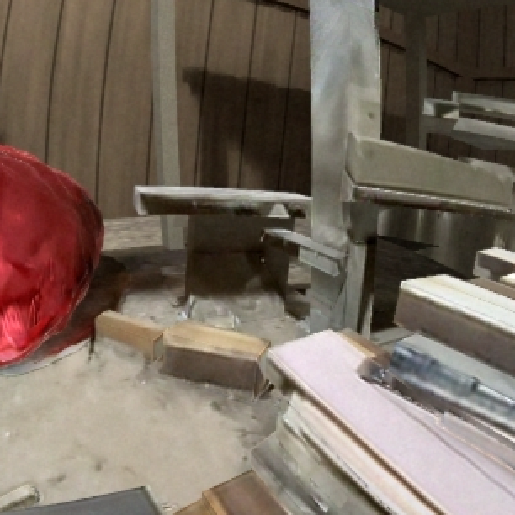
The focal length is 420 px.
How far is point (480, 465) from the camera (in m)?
0.170
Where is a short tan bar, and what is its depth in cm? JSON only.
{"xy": [152, 340], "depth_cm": 42.9}
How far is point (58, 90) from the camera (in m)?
1.077
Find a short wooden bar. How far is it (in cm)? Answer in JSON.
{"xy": [244, 369], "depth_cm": 37.0}
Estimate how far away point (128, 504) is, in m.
0.183
